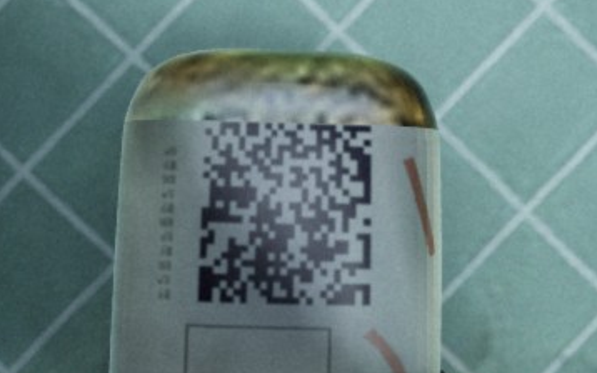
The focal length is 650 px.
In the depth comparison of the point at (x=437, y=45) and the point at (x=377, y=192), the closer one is the point at (x=377, y=192).
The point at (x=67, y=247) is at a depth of 19.5 centimetres.
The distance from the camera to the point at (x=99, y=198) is 19.4 centimetres.
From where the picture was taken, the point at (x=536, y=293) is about 19.4 centimetres away.
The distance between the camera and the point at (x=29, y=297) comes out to 19.6 centimetres.
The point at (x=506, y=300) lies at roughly 19.4 centimetres from the camera.
